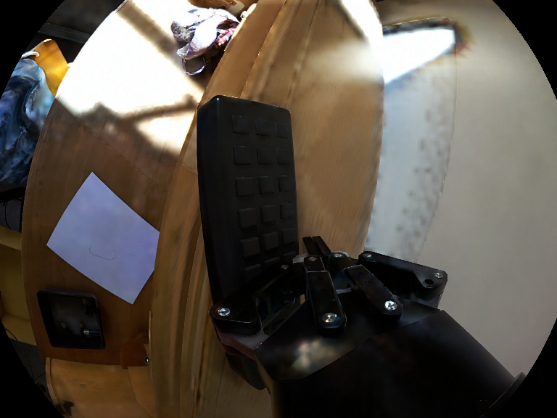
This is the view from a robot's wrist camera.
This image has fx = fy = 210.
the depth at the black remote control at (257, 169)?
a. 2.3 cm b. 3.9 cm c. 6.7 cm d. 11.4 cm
d. 11.4 cm
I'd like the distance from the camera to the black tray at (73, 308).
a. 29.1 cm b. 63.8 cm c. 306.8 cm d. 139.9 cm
a. 29.1 cm
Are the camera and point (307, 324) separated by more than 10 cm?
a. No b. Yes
a. No
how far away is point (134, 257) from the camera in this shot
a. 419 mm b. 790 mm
a. 419 mm
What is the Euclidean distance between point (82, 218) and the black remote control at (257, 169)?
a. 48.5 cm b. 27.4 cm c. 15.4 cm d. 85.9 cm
a. 48.5 cm
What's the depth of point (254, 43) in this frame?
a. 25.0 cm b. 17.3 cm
b. 17.3 cm
